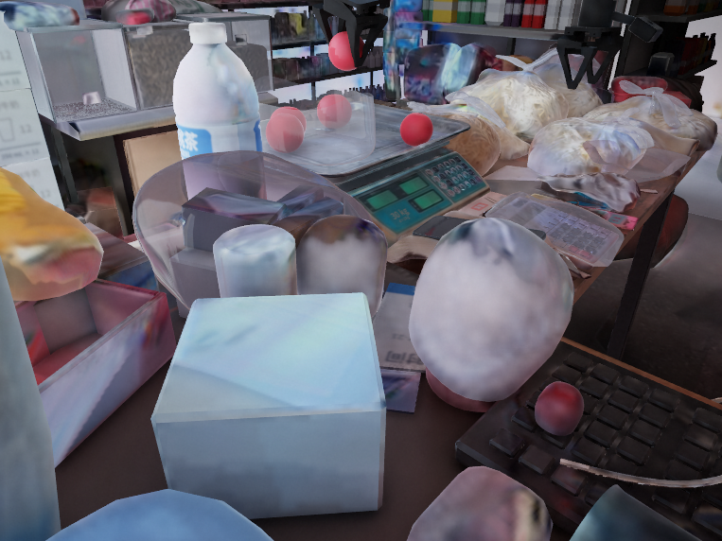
> What is the depth separation between the spot at (343, 469) and the white drink bottle at (219, 102), the farther of the two? [cm] Answer in a sentence.
Depth-wise, the white drink bottle at (219, 102) exceeds the spot at (343, 469) by 22.8 cm.
> Is the pale box at (314, 412) nearer to the camera than the red tomato at (343, 61), or the other way round? Answer in a sentence.
Checking the red tomato at (343, 61) against the pale box at (314, 412), the one with less depth is the pale box.
> Which is farther from the spot the photo was taken from, the spot at (681, 126) or the spot at (45, 324)? Answer in a sentence.
Of the spot at (681, 126) and the spot at (45, 324), the camera is farther from the spot at (681, 126).
> From the camera's point of view, which is nearer: the spot at (77, 317) or the spot at (707, 493)? Answer in a sentence.
Comparing the spot at (77, 317) with the spot at (707, 493), the nearer to the camera is the spot at (707, 493).
> Does the camera see the spot at (508, 159) at a greater distance than the spot at (275, 229)? Reply YES or NO.
YES
